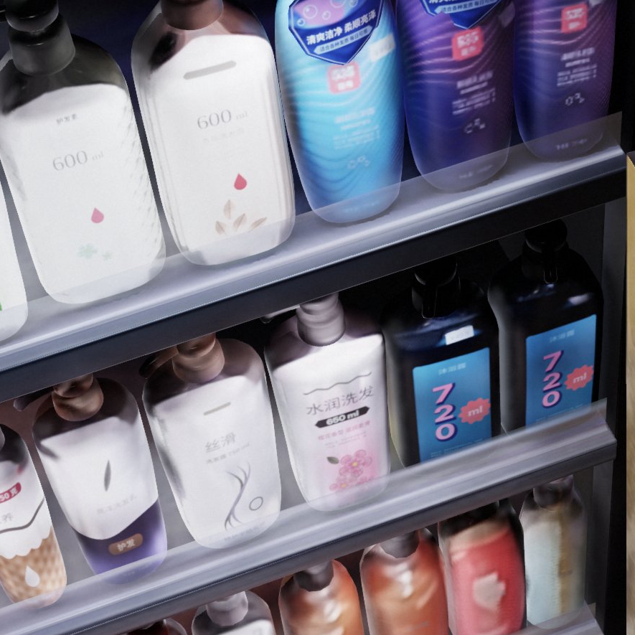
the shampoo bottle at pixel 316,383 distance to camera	1.219 meters
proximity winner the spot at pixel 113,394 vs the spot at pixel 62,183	the spot at pixel 62,183
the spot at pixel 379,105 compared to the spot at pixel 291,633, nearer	the spot at pixel 379,105
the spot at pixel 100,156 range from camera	1.010 meters
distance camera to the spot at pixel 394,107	1.060 meters
